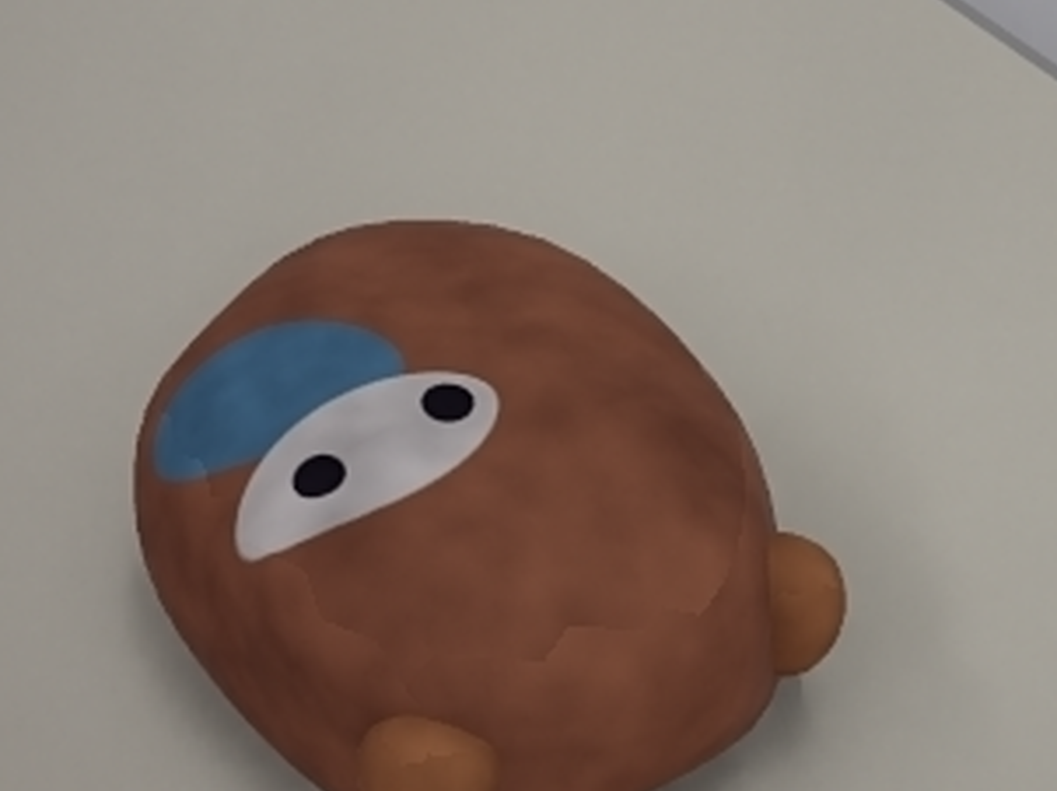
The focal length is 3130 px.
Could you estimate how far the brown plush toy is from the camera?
~37.5cm

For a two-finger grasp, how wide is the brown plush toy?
~7.3cm

